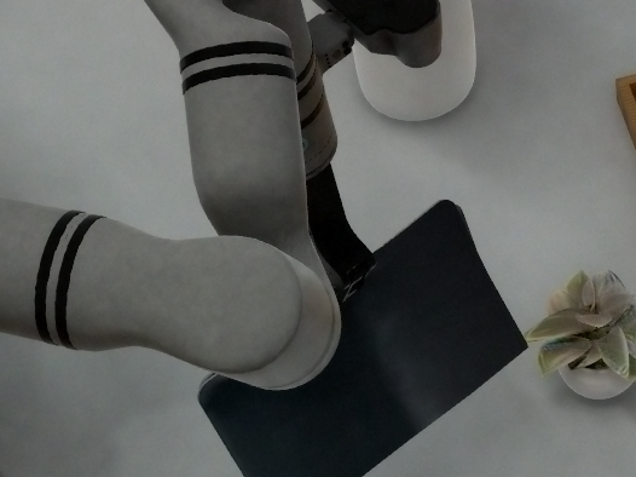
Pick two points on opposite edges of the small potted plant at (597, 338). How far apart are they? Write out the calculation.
Actual size ≈ 7.9 cm
Opposite edges: (567, 384), (630, 291)
Apparent size = √((630 - 567)² + (384 - 291)²) = 112 px
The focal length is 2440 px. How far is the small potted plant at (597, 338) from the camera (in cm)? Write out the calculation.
Depth = focal length × actual size / apparent size = 2440 × 7.9 / 112 = 172.1 cm
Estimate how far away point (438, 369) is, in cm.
159.9
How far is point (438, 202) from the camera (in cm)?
155.5
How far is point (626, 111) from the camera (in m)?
1.845
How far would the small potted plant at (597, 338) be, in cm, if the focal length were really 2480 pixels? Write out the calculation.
Depth = focal length × actual size / apparent size = 2480 × 7.9 / 112 = 174.9 cm
